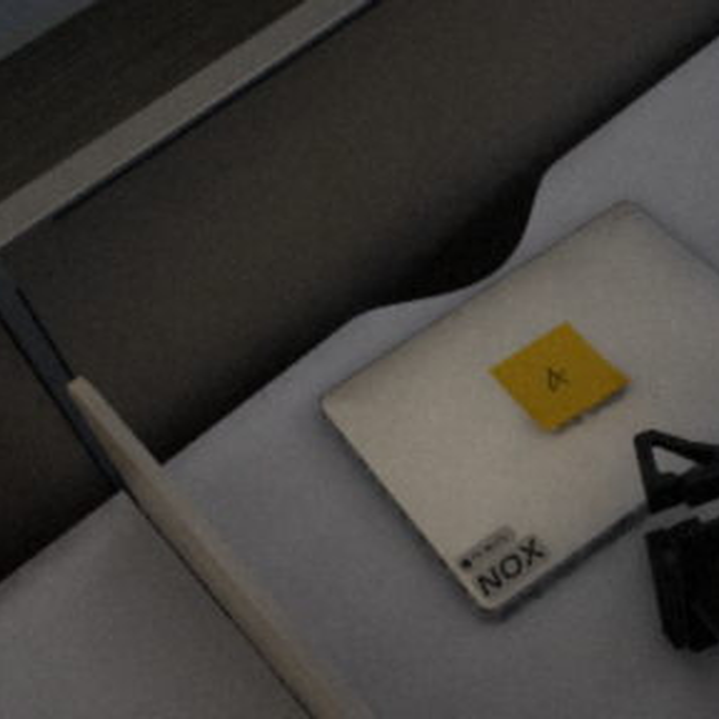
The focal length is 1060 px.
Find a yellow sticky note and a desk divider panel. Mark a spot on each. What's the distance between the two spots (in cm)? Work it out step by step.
Yellow sticky note: at (567, 358), depth ≈ 82.6 cm
Desk divider panel: at (295, 647), depth ≈ 54.9 cm
Offset in the image plane ≈ 25.6 cm
Depth offset = 82.6 − 54.9 = 27.7 cm
Distance = √(offset in the image plane² + depth offset²) = √(25.6² + 27.7²) = 37.7 cm
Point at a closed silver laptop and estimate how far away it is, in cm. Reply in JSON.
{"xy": [400, 415], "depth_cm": 82.0}
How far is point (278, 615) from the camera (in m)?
0.56
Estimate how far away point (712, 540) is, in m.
0.63
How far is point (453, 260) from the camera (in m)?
1.01
